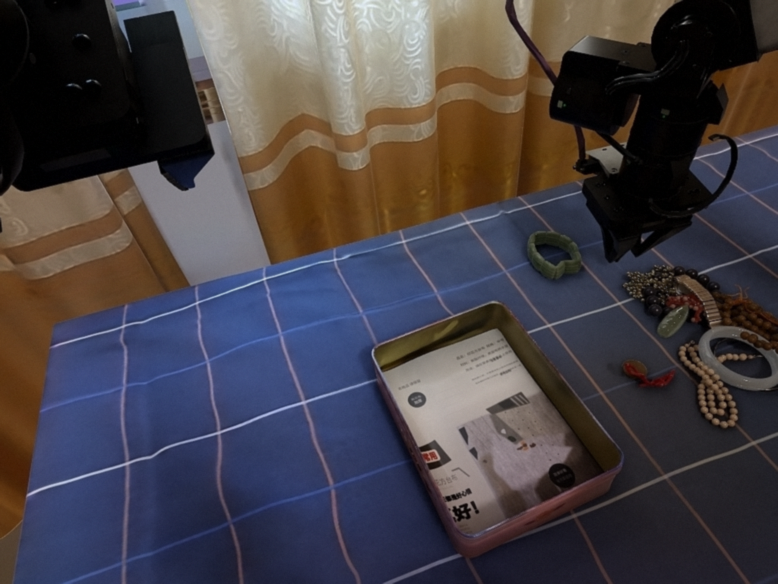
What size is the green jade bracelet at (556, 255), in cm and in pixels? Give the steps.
Actual span ≈ 6.1 cm
Endpoints: (528, 255), (580, 255)
Apparent span = 580 - 528 = 52 px
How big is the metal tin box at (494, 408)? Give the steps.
Actual span ≈ 21.5 cm
Endpoints: (450, 316), (548, 521)
Apparent span = sqrt((548 - 450)^2 + (521 - 316)^2) = 227 px
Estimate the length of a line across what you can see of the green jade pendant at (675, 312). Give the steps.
Actual span ≈ 4.8 cm
Endpoints: (661, 320), (699, 300)
Apparent span = sqrt((699 - 661)^2 + (320 - 300)^2) = 43 px
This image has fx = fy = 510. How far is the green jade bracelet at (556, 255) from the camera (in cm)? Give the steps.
Depth = focal length * actual span / apparent span = 510 * 6.1 / 52 = 59.8 cm
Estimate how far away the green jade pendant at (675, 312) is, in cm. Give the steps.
Depth = focal length * actual span / apparent span = 510 * 4.8 / 43 = 56.9 cm
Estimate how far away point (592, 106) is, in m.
0.447
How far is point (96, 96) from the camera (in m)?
0.170
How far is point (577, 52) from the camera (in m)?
0.436
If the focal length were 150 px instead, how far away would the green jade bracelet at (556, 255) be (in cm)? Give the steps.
Depth = focal length * actual span / apparent span = 150 * 6.1 / 52 = 17.6 cm
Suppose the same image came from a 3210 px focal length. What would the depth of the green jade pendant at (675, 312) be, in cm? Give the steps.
Depth = focal length * actual span / apparent span = 3210 * 4.8 / 43 = 358.3 cm
